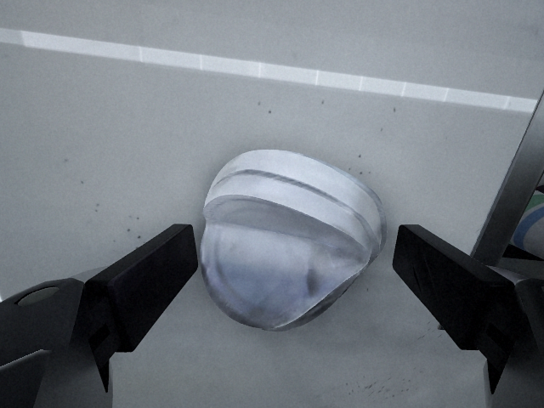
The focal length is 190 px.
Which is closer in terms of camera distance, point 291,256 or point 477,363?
point 291,256

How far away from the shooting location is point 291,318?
8.6cm

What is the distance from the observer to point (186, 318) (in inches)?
5.13

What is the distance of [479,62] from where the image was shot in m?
0.072

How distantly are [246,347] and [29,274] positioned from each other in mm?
135

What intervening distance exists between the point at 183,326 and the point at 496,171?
0.653 feet

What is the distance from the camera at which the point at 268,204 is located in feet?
0.226

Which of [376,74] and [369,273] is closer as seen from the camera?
[376,74]

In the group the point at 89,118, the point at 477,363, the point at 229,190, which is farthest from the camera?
the point at 477,363

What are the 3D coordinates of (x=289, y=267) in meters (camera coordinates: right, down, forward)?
(0.010, 0.030, 0.092)

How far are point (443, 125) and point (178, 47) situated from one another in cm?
12.1

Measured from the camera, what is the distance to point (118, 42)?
0.289 feet

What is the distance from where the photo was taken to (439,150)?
84 millimetres

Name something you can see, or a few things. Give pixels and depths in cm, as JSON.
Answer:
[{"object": "crushed white container", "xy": [297, 278], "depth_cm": 9.2}]

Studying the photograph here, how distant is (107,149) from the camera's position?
0.336ft

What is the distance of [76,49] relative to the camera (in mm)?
91

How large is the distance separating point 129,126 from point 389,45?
0.393ft

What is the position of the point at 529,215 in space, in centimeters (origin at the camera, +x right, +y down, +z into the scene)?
(31.4, 1.4, 19.7)
